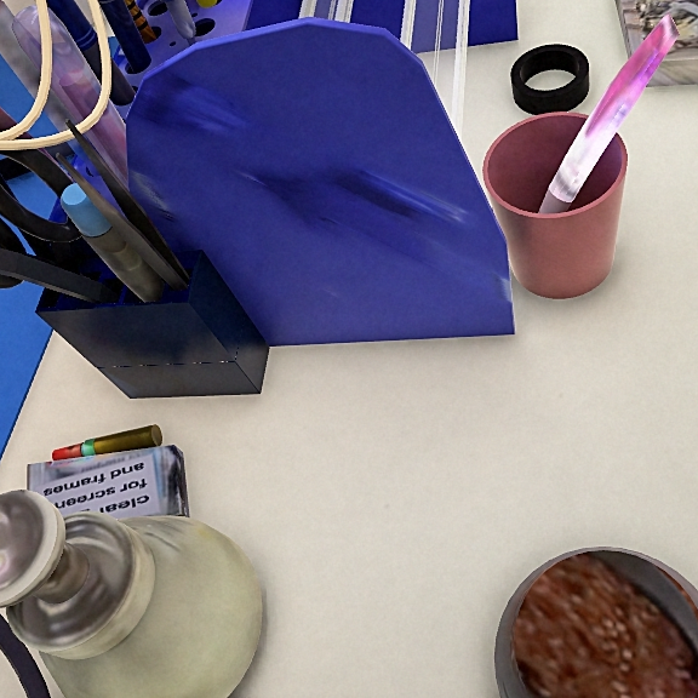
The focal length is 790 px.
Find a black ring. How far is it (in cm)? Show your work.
Location: (562, 96)
Edges: (511, 83), (588, 74)
Span in pixels = √((588 - 511)² + (83 - 74)²) = 78 px
True span ≈ 3.9 cm
Depth = focal length × true span / span in pixels = 790 × 3.9 / 78 = 39.5 cm
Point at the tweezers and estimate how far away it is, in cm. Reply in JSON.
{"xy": [147, 246], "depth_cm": 26.8}
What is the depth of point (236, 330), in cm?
33.5
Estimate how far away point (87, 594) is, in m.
0.24
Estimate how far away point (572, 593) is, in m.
0.24
